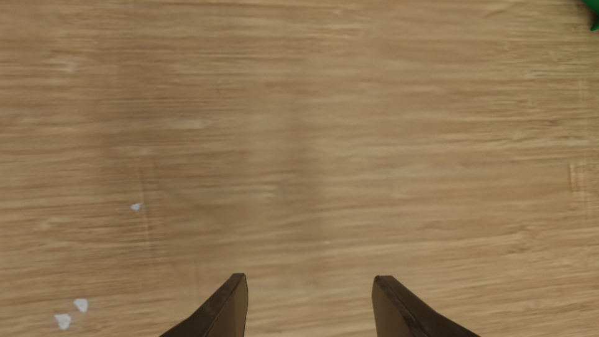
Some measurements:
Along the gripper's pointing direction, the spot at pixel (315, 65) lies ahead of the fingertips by 126mm.
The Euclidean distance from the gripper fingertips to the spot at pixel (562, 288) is 202mm.
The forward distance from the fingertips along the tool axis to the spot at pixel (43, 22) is 115mm.
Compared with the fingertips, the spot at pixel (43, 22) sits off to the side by 124mm to the left.
